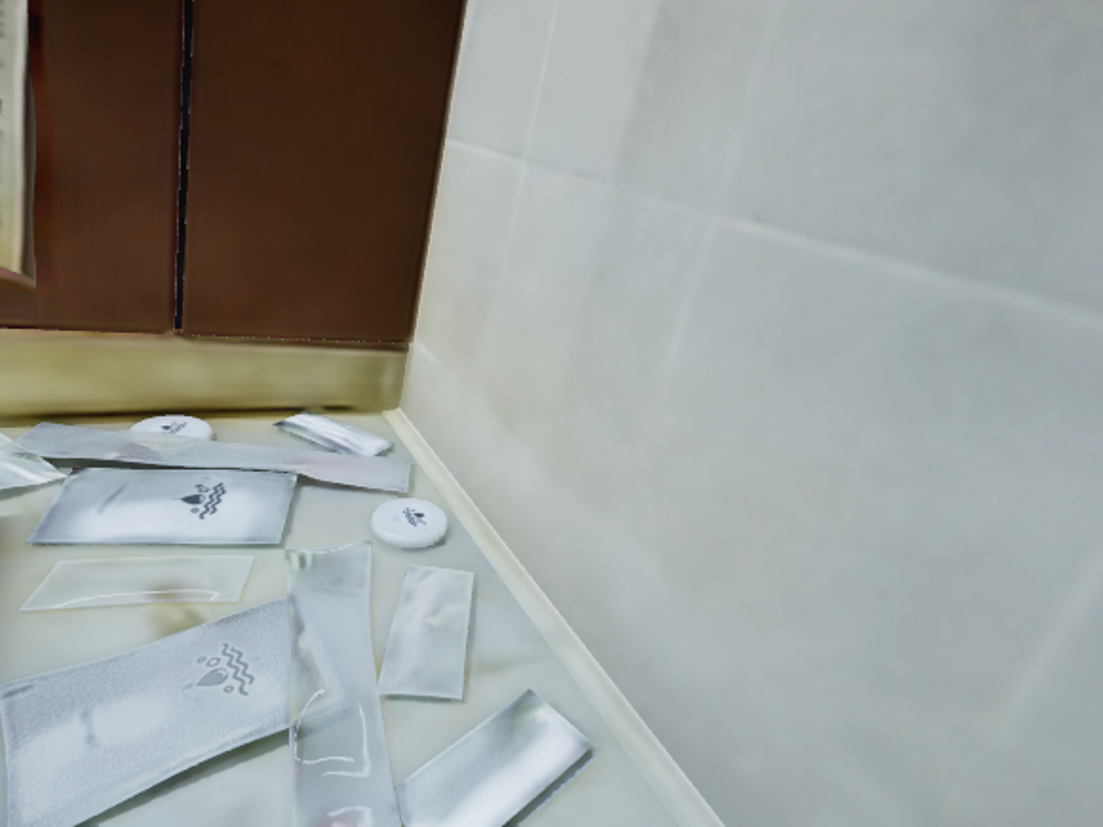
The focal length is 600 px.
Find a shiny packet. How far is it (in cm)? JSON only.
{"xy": [447, 789], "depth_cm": 21.6}
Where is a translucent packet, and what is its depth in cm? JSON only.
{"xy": [320, 759], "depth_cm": 21.2}
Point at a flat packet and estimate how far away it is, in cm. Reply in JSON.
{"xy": [61, 772], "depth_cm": 19.1}
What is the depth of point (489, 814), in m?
0.210
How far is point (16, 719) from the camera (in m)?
0.204
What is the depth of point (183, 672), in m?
0.232
